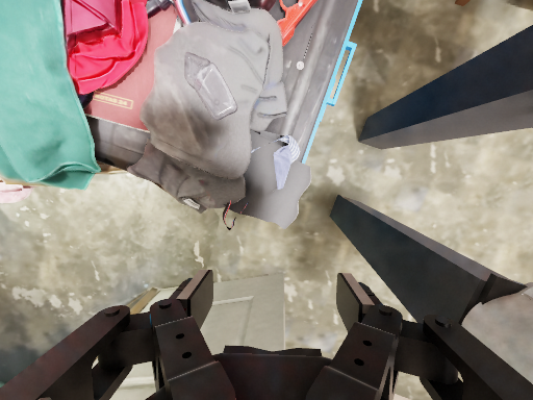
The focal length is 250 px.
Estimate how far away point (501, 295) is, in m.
0.381
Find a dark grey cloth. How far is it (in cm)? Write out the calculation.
Position in the image: (172, 154)
Edges: (211, 208), (255, 8)
Size in the image = sqrt((255 - 211)**2 + (208 - 8)**2) = 205 px
Real size ~ 27.8 cm
Distance = focal length * real size / size in the image = 250 * 27.8 / 205 = 33.9 cm
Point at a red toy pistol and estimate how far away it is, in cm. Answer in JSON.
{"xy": [290, 25], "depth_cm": 34.3}
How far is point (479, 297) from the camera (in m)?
0.394
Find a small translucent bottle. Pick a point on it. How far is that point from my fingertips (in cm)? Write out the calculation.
Where the fingertips would meet: at (274, 286), depth ~ 14.6 cm
Small translucent bottle: at (209, 75), depth ~ 29.0 cm
Ahead = object depth - fingertip depth = 29.0 - 14.6 = 14.4 cm
Right of the fingertips ~ -7.1 cm
Down from the fingertips ~ -19.7 cm
Straight-line distance = sqrt(ahead**2 + right**2 + down**2) = sqrt(14.4**2 + (-7.1)**2 + (-19.7)**2) = 25.4 cm
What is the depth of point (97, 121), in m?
0.400
